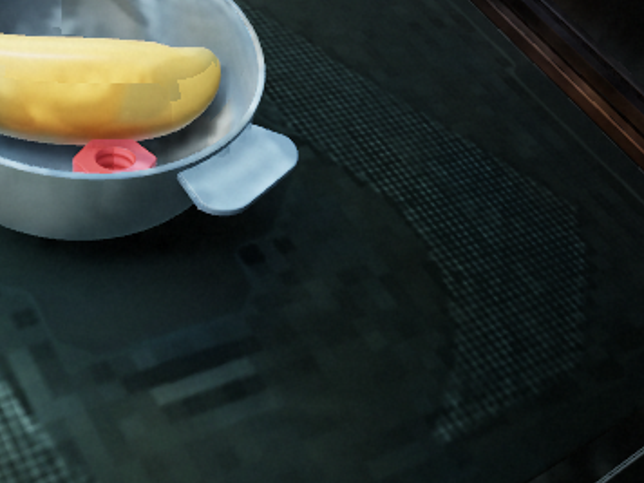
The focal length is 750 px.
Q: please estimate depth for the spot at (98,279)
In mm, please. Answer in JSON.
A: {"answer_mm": 233}
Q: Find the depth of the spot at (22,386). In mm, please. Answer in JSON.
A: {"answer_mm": 205}
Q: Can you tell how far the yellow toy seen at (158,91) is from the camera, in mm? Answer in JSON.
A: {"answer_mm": 242}
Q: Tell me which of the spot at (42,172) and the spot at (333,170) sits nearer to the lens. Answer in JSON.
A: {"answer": "spot at (42,172)"}
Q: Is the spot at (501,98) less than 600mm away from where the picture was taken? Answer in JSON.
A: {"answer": true}
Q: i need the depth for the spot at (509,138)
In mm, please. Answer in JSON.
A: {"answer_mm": 343}
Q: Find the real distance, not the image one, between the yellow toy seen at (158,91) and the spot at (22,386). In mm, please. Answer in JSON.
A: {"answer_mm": 102}
